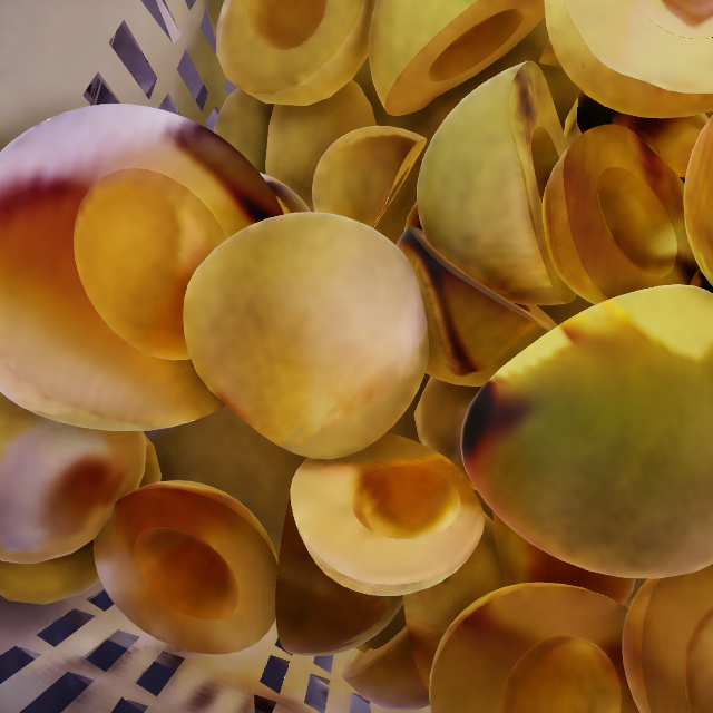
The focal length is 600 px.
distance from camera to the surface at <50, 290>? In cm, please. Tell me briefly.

Estimated at 13.6 cm.

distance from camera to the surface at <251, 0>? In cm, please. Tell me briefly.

Estimated at 19.9 cm.

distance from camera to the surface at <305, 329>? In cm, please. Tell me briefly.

Estimated at 13.6 cm.

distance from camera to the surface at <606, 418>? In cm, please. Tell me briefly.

Estimated at 12.2 cm.

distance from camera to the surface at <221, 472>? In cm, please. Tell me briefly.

Estimated at 22.7 cm.

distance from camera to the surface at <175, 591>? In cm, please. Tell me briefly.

Estimated at 18.9 cm.

